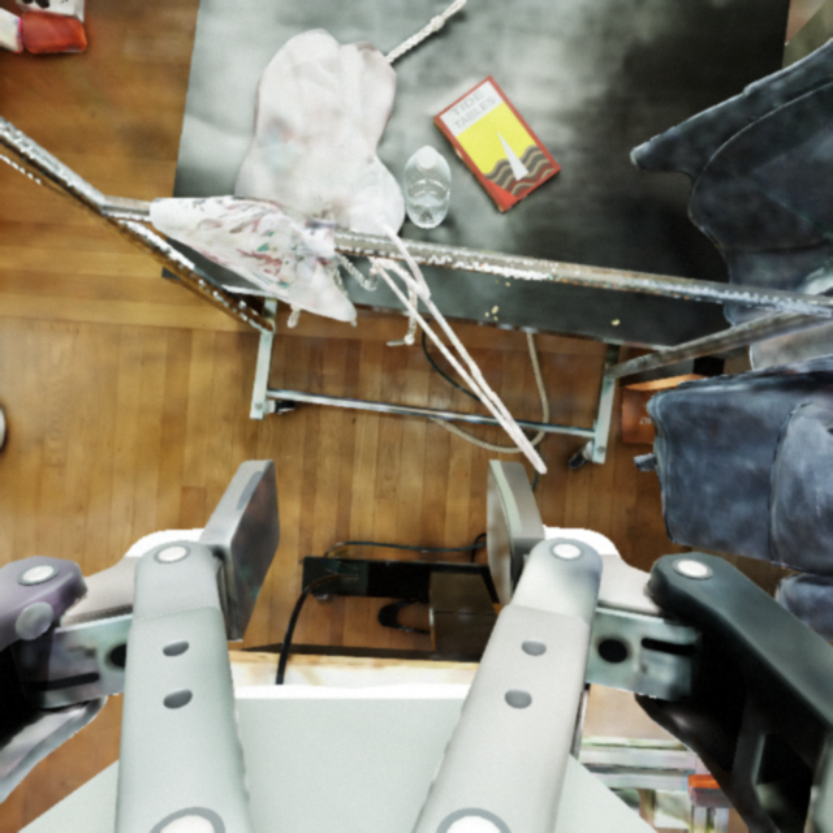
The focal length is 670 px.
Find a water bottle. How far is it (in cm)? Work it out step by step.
Pixel: (434, 186)
Edge pixels: (405, 190), (449, 190)
Size in pixels = 449 - 405 = 44 px
True size ≈ 5.9 cm
Distance = focal length · true size / size in pixels = 670 · 5.9 / 44 = 89.8 cm
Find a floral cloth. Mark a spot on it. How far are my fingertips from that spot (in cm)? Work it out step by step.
Where the fingertips would meet: at (384, 495), depth ≈ 15.9 cm
Floral cloth: at (288, 258), depth ≈ 63.9 cm
Ahead = object depth - fingertip depth = 63.9 - 15.9 = 48.0 cm
Right of the fingertips ≈ -11.4 cm
Down from the fingertips ≈ -16.9 cm
Straight-line distance = √(ahead² + right² + down²) = √(48.0² + (-11.4)² + (-16.9)²) = 52.1 cm
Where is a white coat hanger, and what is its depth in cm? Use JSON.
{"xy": [385, 229], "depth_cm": 61.8}
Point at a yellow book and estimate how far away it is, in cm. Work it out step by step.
Pixel: (516, 147)
Edge pixels: (460, 97), (532, 192)
Size in pixels = √((532 - 460)² + (192 - 97)²) = 119 px
True size ≈ 18.0 cm
Distance = focal length · true size / size in pixels = 670 · 18.0 / 119 = 101.3 cm
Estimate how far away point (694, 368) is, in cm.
108.0
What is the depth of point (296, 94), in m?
1.004
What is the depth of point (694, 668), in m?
0.105
